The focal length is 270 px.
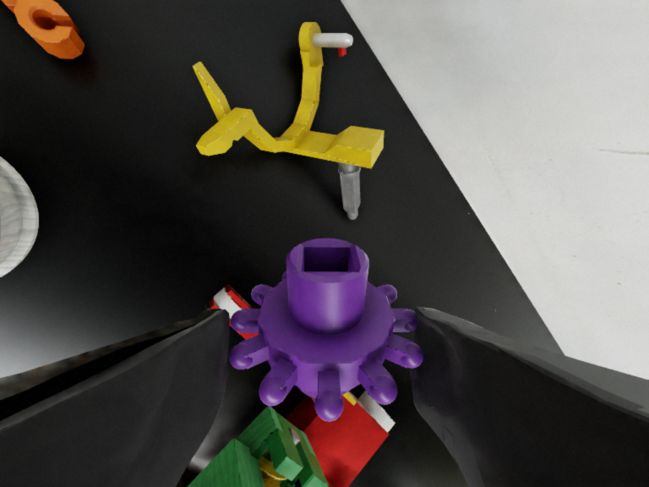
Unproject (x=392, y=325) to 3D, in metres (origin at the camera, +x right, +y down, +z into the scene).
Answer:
(0.017, 0.021, 0.066)

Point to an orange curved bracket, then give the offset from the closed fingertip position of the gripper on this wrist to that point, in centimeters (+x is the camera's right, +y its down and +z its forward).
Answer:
(44, 10), offset (-13.6, -14.0, 5.3)

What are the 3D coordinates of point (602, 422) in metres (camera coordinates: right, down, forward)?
(0.027, 0.018, 0.026)

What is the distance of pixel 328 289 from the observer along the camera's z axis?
5.6 centimetres

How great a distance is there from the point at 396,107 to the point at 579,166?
153 mm

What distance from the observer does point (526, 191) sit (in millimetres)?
256

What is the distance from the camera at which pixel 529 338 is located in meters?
0.433

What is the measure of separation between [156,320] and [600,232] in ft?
1.244

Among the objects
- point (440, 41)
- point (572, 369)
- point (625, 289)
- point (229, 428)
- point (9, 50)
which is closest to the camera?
point (572, 369)

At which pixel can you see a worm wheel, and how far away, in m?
(347, 347), 0.059 m

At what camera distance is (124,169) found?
17.0cm

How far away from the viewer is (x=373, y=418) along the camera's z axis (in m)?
0.255

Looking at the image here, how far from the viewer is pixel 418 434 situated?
34.5cm

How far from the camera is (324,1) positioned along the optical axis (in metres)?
0.208

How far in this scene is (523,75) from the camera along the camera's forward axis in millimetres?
180

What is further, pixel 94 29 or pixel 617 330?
pixel 617 330

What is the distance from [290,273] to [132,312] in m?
0.181

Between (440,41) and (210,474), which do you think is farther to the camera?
(440,41)

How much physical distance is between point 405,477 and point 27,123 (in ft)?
1.646

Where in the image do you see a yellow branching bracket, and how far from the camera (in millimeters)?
(301,140), 199 millimeters
